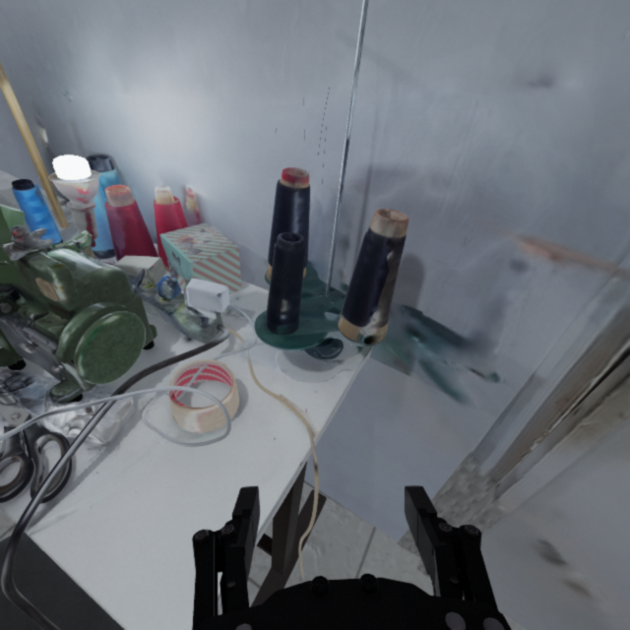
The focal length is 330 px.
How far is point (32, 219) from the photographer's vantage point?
0.688 meters

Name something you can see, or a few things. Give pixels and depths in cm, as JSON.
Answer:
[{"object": "large red thread cone", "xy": [118, 213], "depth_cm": 62.3}, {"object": "green thread stand", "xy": [316, 324], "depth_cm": 49.2}, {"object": "lit white bulb lamp", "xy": [75, 185], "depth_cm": 52.6}, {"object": "green overlock machine", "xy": [70, 323], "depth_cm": 39.1}, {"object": "black thread cone", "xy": [282, 275], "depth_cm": 41.5}]

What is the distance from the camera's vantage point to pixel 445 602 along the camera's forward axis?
0.100 m

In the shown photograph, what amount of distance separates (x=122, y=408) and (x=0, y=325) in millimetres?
196

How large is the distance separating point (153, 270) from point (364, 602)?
0.616 m

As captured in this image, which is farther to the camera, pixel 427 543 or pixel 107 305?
pixel 107 305

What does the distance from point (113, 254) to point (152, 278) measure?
0.750 feet

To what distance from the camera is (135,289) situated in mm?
502

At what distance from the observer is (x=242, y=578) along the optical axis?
112mm

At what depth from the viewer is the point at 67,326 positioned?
15.34 inches

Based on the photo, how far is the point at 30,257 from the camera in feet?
1.224

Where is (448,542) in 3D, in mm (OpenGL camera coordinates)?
(51, -87, -127)

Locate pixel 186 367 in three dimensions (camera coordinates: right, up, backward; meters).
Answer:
(-0.184, -0.075, -0.476)

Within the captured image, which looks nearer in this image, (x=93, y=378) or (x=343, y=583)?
(x=343, y=583)

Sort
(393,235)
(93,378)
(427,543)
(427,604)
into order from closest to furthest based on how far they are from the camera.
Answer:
(427,604)
(427,543)
(393,235)
(93,378)

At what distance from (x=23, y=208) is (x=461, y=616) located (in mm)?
911

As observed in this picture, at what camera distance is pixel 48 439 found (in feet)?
1.389

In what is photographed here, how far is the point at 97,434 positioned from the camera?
1.399 feet
